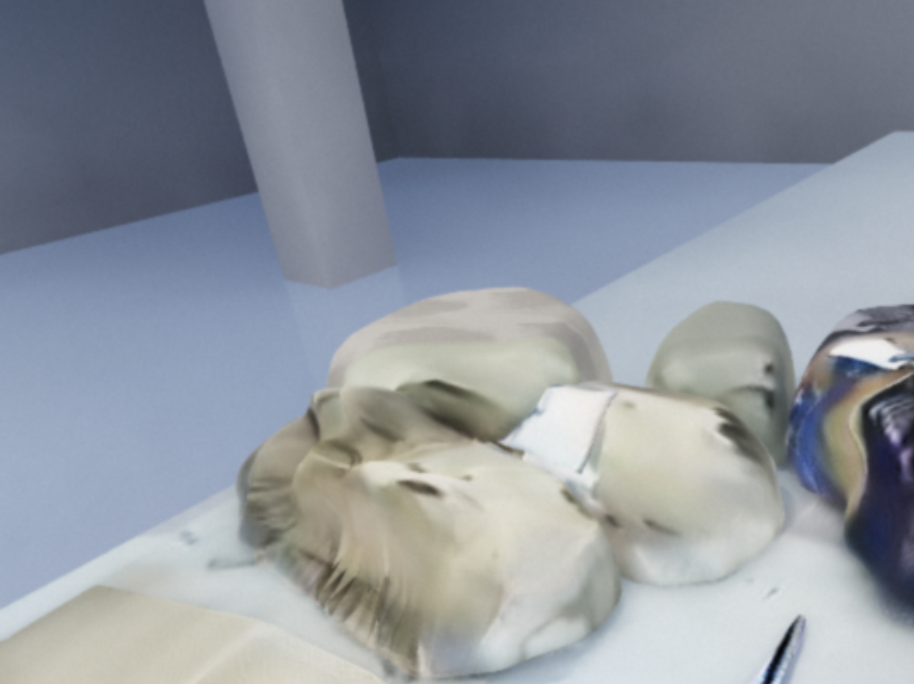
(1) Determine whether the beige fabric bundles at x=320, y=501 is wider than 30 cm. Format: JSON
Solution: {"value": false}
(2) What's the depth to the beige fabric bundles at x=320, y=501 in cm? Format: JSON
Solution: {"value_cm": 55.0}
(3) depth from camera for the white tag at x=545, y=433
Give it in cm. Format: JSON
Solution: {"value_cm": 57.1}
